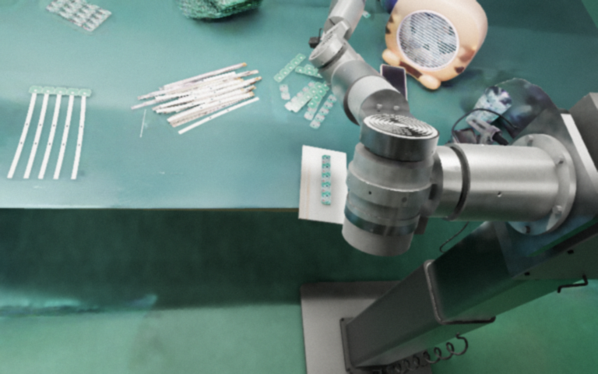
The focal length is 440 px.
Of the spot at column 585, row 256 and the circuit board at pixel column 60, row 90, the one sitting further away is the circuit board at pixel column 60, row 90.
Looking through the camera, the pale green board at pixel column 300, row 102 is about one hundred twenty-seven centimetres away.
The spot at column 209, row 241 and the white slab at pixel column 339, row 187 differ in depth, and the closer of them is the white slab at pixel column 339, row 187.
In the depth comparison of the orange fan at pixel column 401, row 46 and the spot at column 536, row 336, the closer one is the orange fan at pixel column 401, row 46.
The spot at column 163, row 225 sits one hundred eighty centimetres from the camera.
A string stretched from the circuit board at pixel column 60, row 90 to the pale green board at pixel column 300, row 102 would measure sixty-three centimetres.
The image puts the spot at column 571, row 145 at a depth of fifty-five centimetres.
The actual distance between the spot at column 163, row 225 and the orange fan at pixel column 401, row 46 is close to one hundred thirteen centimetres.
